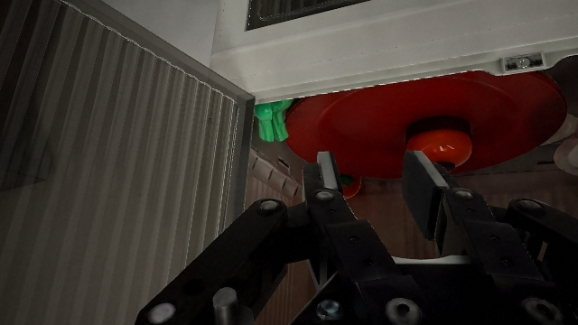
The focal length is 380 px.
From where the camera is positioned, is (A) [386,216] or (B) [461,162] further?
(A) [386,216]

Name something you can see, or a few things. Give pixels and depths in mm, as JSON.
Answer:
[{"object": "green toy", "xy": [267, 111], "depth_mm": 308}]

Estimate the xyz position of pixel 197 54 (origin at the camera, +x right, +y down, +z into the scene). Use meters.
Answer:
(-0.188, -0.221, 0.778)

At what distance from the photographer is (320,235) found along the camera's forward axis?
0.345 ft

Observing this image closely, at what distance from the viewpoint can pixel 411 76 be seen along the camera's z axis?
0.260m

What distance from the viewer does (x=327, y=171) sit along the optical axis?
14.5 cm

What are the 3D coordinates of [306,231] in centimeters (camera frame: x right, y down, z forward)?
(0.6, 2.2, 11.9)

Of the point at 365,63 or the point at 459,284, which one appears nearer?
the point at 459,284

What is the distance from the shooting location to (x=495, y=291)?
0.076 metres

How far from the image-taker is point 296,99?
33.7cm

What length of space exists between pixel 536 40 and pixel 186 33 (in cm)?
72.0

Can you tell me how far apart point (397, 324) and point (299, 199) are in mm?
423

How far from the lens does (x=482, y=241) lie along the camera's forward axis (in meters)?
0.094

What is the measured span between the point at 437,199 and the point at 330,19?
198 millimetres

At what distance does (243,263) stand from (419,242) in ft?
1.439

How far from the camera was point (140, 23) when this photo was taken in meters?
0.876

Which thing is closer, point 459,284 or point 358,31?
point 459,284

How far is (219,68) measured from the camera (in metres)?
0.319
